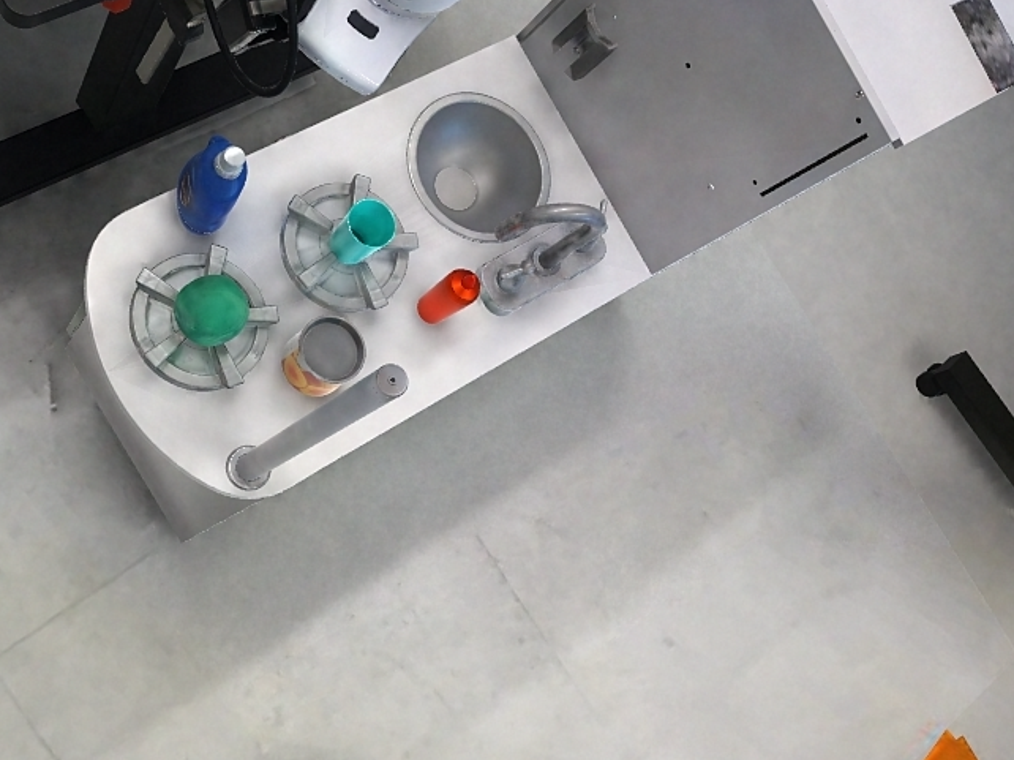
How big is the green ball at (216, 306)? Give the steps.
Actual span ~ 6.4 cm
Opposite edges: (181, 330), (241, 290)
Span in the image = sqrt((241 - 181)**2 + (330 - 290)**2) = 72 px
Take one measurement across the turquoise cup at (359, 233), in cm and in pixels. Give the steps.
Actual span ~ 6.8 cm
Opposite edges: (338, 256), (386, 207)
Span in the image = sqrt((386 - 338)**2 + (256 - 207)**2) = 69 px
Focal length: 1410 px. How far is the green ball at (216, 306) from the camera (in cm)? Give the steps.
Depth = focal length * actual span / span in the image = 1410 * 6.4 / 72 = 125.3 cm
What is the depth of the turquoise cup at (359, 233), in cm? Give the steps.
Depth = focal length * actual span / span in the image = 1410 * 6.8 / 69 = 139.0 cm
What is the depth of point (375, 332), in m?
1.40
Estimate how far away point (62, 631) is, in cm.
166.2
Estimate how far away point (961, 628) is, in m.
2.18
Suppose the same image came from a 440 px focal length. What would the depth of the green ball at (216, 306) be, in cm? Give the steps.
Depth = focal length * actual span / span in the image = 440 * 6.4 / 72 = 39.1 cm
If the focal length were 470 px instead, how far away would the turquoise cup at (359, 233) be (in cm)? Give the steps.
Depth = focal length * actual span / span in the image = 470 * 6.8 / 69 = 46.3 cm
